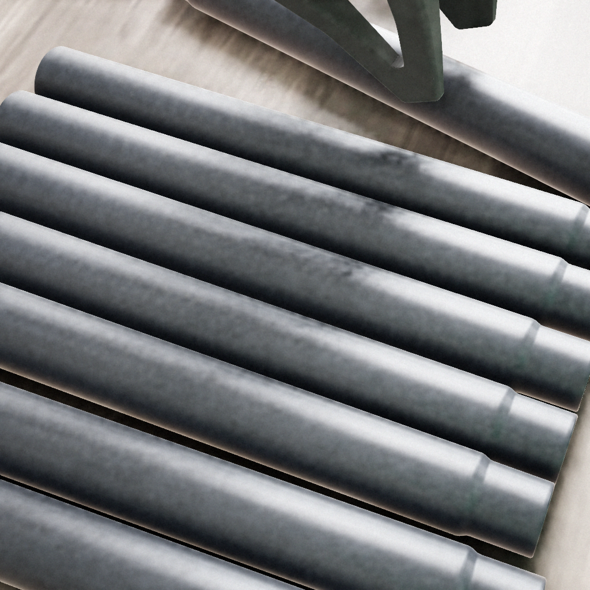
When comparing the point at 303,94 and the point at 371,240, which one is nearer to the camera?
the point at 371,240

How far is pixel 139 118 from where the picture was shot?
312 millimetres

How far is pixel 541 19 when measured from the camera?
347 millimetres

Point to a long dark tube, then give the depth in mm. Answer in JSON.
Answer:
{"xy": [133, 473], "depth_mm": 230}

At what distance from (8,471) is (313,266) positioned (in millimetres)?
99

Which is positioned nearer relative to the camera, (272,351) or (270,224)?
(272,351)

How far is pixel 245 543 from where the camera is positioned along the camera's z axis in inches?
8.69

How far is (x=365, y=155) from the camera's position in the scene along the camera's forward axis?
28.5 cm

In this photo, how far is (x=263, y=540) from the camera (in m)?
0.219

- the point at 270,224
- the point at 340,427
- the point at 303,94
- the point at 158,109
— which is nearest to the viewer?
the point at 340,427

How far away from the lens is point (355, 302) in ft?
0.840

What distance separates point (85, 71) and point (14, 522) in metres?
0.165

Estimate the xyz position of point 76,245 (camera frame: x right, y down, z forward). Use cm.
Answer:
(-6.6, -1.5, 27.6)

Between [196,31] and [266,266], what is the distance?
142 mm

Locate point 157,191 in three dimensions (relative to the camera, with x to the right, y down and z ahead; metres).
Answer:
(-0.044, -0.033, 0.294)

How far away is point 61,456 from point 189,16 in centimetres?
20.5

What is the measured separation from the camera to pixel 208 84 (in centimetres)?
34.5

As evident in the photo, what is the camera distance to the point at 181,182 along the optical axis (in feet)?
0.950
